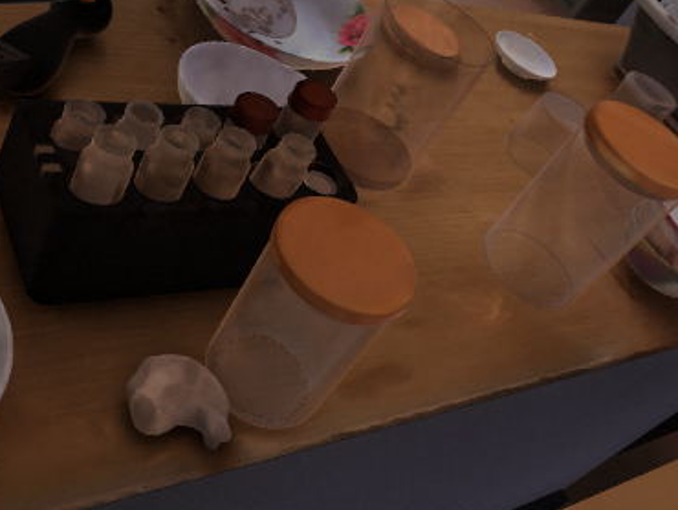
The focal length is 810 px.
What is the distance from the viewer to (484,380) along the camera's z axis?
62.1 centimetres

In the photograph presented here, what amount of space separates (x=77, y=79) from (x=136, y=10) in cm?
13.2

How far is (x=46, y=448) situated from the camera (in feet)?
1.402

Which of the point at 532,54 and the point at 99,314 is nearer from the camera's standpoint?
the point at 99,314

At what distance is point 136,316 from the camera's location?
0.511 meters

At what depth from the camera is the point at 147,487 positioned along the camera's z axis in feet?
1.443

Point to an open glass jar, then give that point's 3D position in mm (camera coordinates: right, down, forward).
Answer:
(393, 134), at (43, -97, 658)

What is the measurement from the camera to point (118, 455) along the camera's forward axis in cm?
44.4

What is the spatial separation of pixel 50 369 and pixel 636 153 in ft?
1.469

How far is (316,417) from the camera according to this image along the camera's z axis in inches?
20.65

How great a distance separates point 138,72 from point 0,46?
0.336 m

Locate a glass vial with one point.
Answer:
(273, 171)

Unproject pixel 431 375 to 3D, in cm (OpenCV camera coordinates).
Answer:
(6.8, 8.9, 59.9)

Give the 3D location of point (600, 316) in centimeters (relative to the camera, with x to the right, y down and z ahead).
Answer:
(23.7, 5.6, 74.7)

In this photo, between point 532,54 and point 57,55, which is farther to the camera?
point 532,54

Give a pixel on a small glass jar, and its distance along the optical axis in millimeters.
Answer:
[270,323], 440 millimeters

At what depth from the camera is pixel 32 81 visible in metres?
0.576

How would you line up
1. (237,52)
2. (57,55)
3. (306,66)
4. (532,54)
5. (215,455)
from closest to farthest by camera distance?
1. (215,455)
2. (57,55)
3. (237,52)
4. (306,66)
5. (532,54)

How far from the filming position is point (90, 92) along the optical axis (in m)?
0.632
